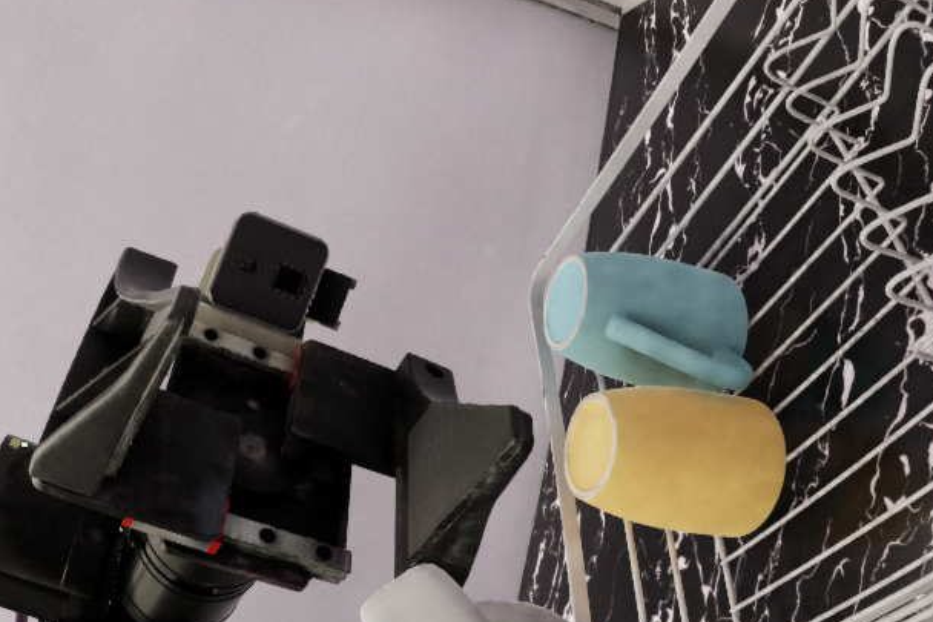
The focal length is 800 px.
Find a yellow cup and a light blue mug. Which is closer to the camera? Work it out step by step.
Yellow cup: pixel (675, 467), depth ~ 38.6 cm
Light blue mug: pixel (626, 300), depth ~ 43.1 cm
Compare the depths: 38.6 < 43.1
Closer: yellow cup
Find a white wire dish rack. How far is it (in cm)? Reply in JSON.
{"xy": [629, 142], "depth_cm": 43.8}
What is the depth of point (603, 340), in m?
0.438
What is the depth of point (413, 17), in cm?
70.7
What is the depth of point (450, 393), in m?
0.302
